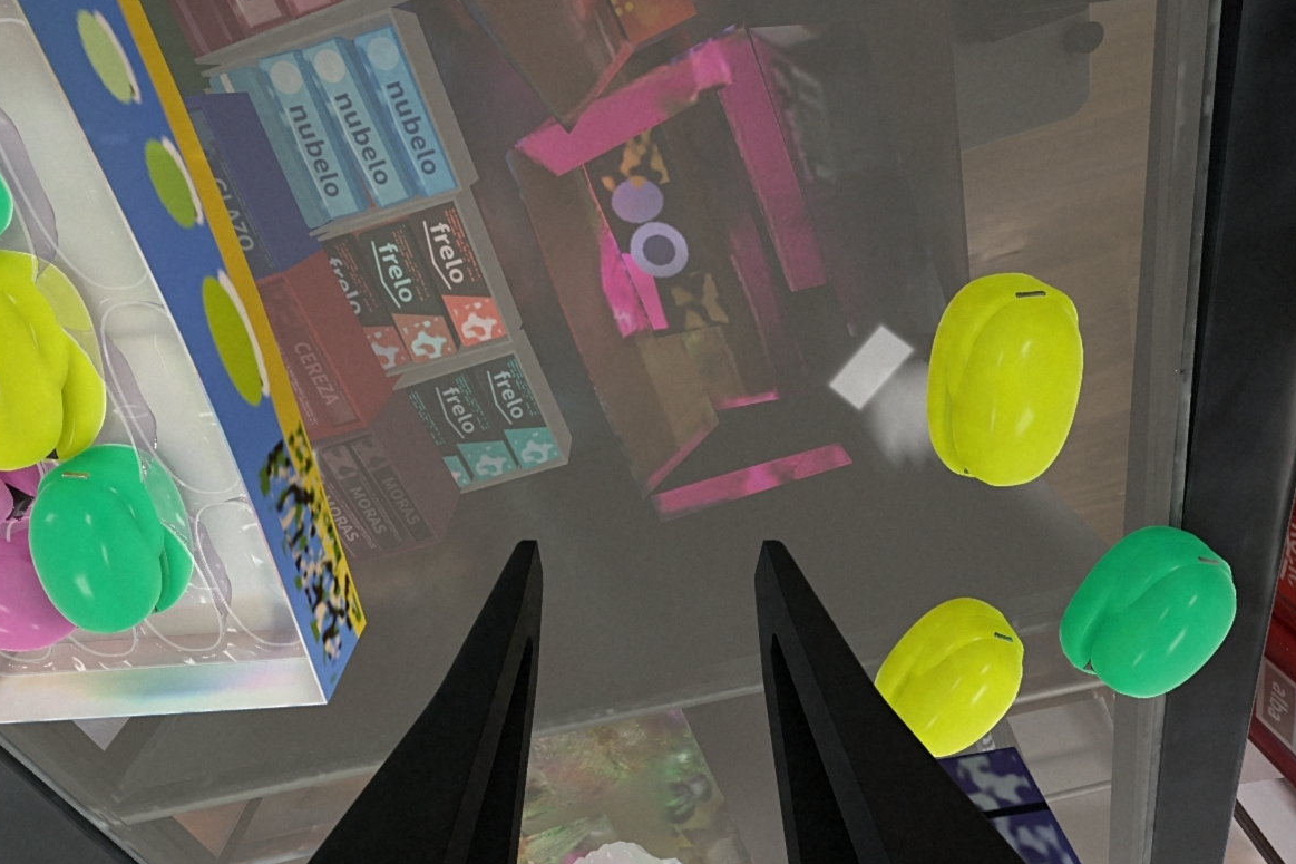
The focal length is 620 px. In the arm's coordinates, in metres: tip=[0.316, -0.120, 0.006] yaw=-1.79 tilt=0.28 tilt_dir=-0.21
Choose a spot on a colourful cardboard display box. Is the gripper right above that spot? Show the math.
Colourful cardboard display box: at (88, 46)
Going straight down, the gripper lands at: (643, 384)
Offset right in the image ≈ -0.110 m
Offset up in the image ≈ 0.086 m
Image right, in the arm's axes = (cos(yaw), sin(yaw)) = (cos(-1.79), sin(-1.79)) = (-0.217, -0.976)
Image up, in the arm's axes = (-sin(yaw), cos(yaw)) = (0.976, -0.217)
Move = offset right × image right + offset up × image up = -0.110 × (-0.217, -0.976) + 0.086 × (0.976, -0.217) = (0.108, 0.089) m
Target = tip + move = (0.316, -0.120) + (0.108, 0.089) = (0.424, -0.031) m
Length of the move = √(0.108² + 0.089²) = 0.140 m
Lined up (within 0.02 m)? 0.140 ≥ 0.02, so no
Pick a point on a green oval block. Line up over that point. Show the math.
Green oval block: at (110, 550)
Going straight down, the gripper lands at: (643, 384)
Offset right in the image ≈ -0.144 m
Offset up in the image ≈ -0.035 m
Image right, in the arm's axes = (cos(yaw), sin(yaw)) = (cos(-1.79), sin(-1.79)) = (-0.217, -0.976)
Image up, in the arm's axes = (-sin(yaw), cos(yaw)) = (0.976, -0.217)
Move = offset right × image right + offset up × image up = -0.144 × (-0.217, -0.976) + (-0.035) × (0.976, -0.217) = (-0.003, 0.148) m
Target = tip + move = (0.316, -0.120) + (-0.003, 0.148) = (0.313, 0.028) m
Length of the move = √((-0.003)² + 0.148²) = 0.148 m
Lined up before the move (within 0.02 m)? 0.148 ≥ 0.02, so no
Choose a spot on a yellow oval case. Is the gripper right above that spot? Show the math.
Yellow oval case: at (977, 385)
Going straight down, the gripper lands at: (643, 384)
Offset right in the image ≈ 0.082 m
Offset up in the image ≈ 0.012 m
Image right, in the arm's axes = (cos(yaw), sin(yaw)) = (cos(-1.79), sin(-1.79)) = (-0.217, -0.976)
Image up, in the arm's axes = (-sin(yaw), cos(yaw)) = (0.976, -0.217)
Move = offset right × image right + offset up × image up = 0.082 × (-0.217, -0.976) + 0.012 × (0.976, -0.217) = (-0.006, -0.083) m
Target = tip + move = (0.316, -0.120) + (-0.006, -0.083) = (0.310, -0.203) m
Length of the move = √((-0.006)² + (-0.083)²) = 0.083 m
Lined up (within 0.02 m)? 0.083 ≥ 0.02, so no
